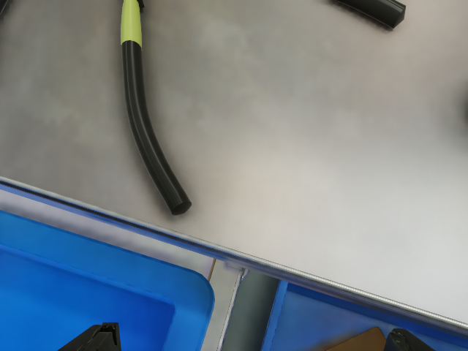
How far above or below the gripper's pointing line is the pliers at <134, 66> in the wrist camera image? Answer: Up 3.5cm.
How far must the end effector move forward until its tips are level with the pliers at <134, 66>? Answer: 11.6cm.
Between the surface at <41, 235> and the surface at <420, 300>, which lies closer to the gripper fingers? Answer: The surface at <420, 300>.
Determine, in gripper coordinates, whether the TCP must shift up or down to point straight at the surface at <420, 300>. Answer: Down.
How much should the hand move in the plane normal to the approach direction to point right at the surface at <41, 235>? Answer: Left 10.6cm; down 5.3cm.
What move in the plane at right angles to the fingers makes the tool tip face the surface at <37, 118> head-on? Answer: Left 9.0cm; up 1.3cm.
